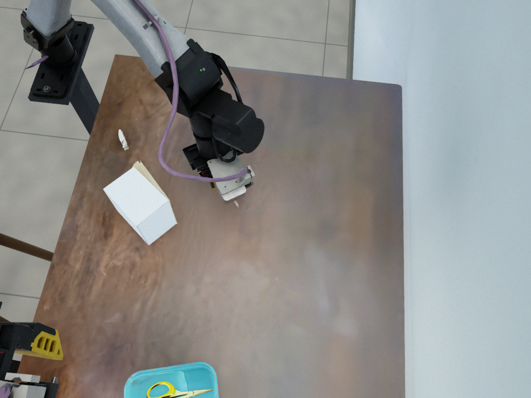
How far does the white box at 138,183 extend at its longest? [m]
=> about 0.129 metres
